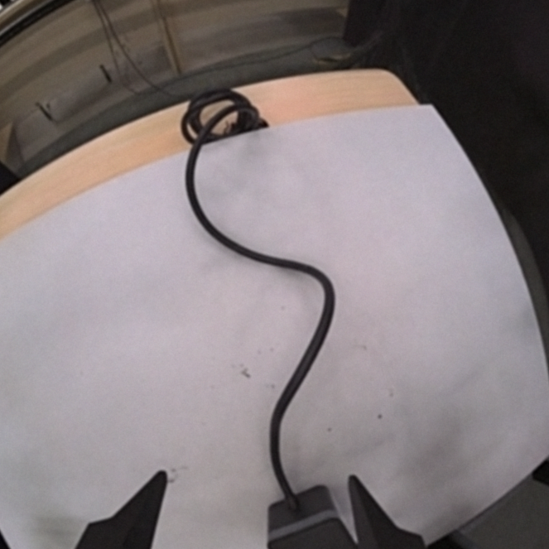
**Question:** distance from camera to the spot at pixel (191,198) (mm)?
**Answer:** 215 mm

**Question:** Distance between the spot at pixel (219,89) and the black power cord at (192,162) please
Give it in mm.
**Answer:** 110 mm

**Question:** Could you check if the black cube power strip at (292,535) is closer to the camera than 300 mm?
**Answer:** yes

**Question:** I want to know how far the spot at pixel (310,493) is from the camera. Give it in mm.
**Answer:** 193 mm

**Question:** Work out how far the black power cord at (192,162) is from the camera's viewpoint. Give it in mm.
**Answer:** 203 mm

**Question:** Compute the depth of the spot at pixel (219,89) in camera coordinates. Give it in mm.
**Answer:** 244 mm

**Question:** quick check: the spot at pixel (273,457) or the spot at pixel (183,123) closer to cam?
**Answer:** the spot at pixel (273,457)

